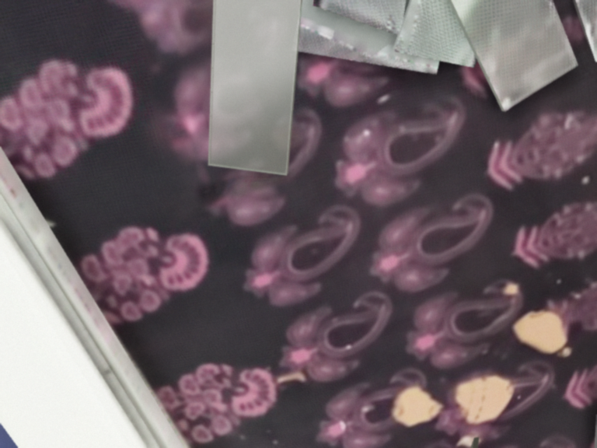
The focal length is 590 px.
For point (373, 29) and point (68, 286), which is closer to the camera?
point (373, 29)

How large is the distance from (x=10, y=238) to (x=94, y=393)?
60mm

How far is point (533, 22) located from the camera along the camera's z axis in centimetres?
17.8

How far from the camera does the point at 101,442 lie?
0.696 ft

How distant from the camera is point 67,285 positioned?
0.689ft

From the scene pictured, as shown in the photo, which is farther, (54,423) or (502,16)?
(54,423)

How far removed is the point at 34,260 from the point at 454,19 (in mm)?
157

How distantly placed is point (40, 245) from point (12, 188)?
0.021 m

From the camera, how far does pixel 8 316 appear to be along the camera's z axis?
0.652 feet

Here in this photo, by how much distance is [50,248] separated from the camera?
20.9 cm

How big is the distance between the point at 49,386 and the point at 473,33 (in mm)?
181

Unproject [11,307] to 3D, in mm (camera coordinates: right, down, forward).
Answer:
(-96, 28, 198)

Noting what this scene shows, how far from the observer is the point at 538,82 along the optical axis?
0.611 ft

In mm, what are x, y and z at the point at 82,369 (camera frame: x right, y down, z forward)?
(-75, 50, 206)

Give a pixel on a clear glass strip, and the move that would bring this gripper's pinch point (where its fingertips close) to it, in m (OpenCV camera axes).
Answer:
(265, 27), offset (-0.014, -0.104, 0.081)

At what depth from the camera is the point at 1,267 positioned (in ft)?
0.635

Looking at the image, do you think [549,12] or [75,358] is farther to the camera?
[75,358]

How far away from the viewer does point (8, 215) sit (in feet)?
0.648
